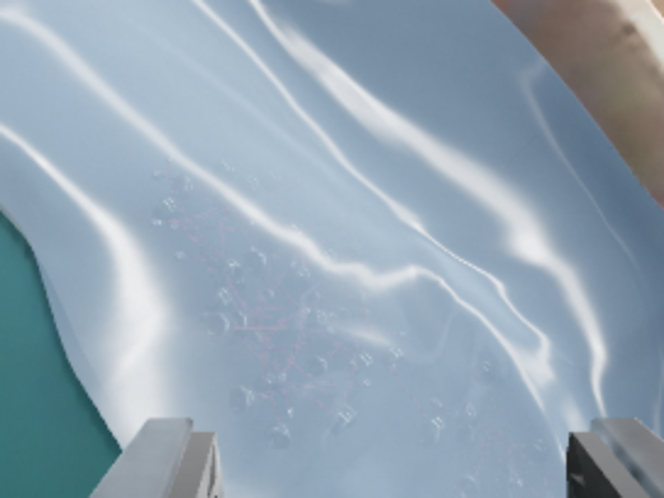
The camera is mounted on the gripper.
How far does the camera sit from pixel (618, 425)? 10.0 cm.
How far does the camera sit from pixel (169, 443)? 9.5 cm.
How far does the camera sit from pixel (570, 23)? 41.1 cm.
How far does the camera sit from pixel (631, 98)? 38.8 cm.
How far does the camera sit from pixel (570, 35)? 41.0 cm.
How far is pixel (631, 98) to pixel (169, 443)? 31.8 cm.
